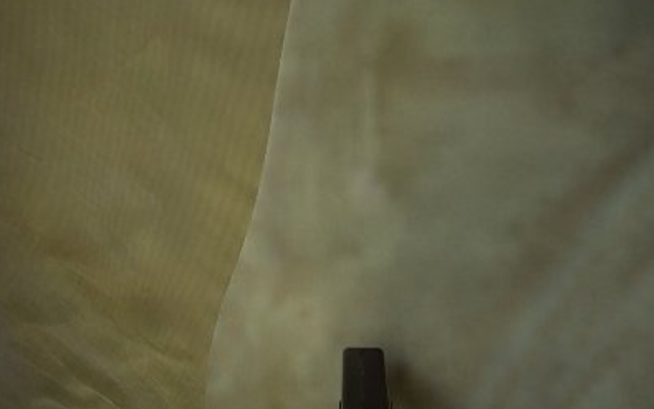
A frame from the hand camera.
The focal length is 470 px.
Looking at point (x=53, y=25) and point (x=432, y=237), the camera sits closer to point (x=432, y=237).
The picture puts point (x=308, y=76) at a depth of 0.140 metres.
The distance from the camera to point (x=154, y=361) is 0.469 metres.
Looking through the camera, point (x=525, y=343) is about 0.094 metres away.
